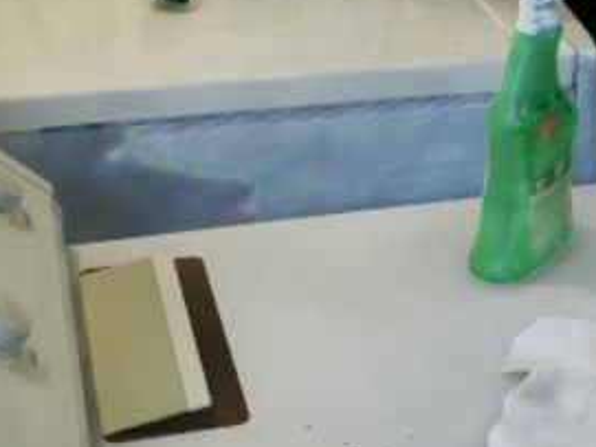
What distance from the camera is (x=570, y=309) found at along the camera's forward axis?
1.024 meters

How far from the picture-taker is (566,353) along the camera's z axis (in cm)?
96.7

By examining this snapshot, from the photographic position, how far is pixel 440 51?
4.085ft

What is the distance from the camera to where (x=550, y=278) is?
1.063m

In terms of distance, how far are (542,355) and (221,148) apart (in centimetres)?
39.0

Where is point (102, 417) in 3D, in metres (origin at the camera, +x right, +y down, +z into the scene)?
(-0.131, 0.130, 0.914)

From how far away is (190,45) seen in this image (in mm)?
1268

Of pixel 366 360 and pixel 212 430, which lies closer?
pixel 212 430

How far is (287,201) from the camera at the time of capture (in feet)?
4.138

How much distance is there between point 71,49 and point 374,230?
0.343 meters

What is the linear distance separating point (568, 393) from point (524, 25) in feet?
0.904

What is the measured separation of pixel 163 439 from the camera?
0.897 m

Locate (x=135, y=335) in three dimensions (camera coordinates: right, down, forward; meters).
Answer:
(-0.118, 0.081, 0.988)

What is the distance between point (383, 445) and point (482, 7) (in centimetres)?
60.8

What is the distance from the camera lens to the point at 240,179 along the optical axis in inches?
48.87

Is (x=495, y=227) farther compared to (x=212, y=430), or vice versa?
(x=495, y=227)
